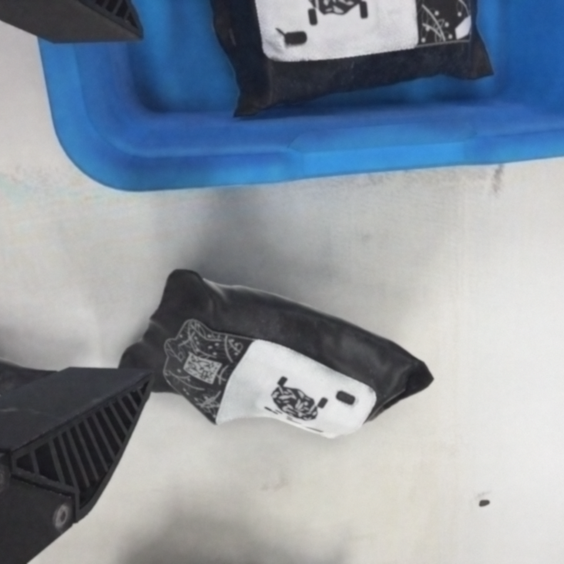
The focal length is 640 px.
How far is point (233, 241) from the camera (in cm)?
31.1
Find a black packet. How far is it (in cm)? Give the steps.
Location: (333, 370)
Edges: (147, 327), (391, 407)
Apparent size = sqrt((391 - 147)^2 + (407 - 327)^2) = 257 px
True size ≈ 12.0 cm
Depth = focal length * true size / apparent size = 640 * 12.0 / 257 = 29.9 cm
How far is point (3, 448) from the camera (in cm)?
11.9
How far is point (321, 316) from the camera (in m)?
0.28
